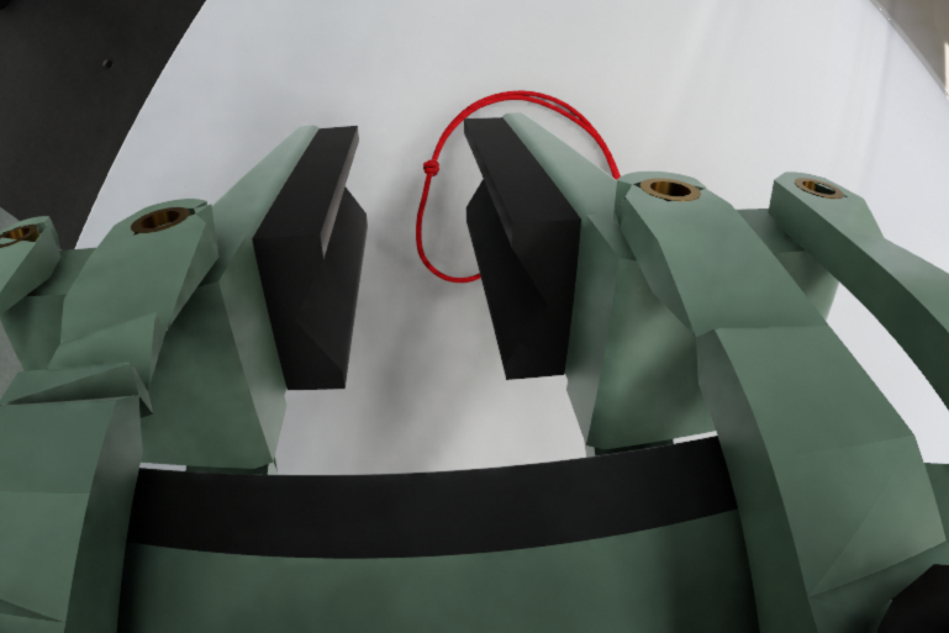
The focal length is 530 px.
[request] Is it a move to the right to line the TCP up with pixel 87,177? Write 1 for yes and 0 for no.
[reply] 0
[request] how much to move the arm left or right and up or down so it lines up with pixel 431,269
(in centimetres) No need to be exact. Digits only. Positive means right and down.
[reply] [+0, +3]
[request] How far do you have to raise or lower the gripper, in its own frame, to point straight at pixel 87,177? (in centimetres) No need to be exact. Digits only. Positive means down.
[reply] +9
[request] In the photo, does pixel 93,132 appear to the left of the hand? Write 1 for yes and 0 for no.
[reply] 1
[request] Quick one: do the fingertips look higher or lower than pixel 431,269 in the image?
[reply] higher
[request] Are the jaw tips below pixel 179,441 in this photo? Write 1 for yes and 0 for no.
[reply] 0
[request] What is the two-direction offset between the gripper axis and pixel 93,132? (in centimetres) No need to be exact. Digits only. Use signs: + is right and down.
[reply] [-28, +6]
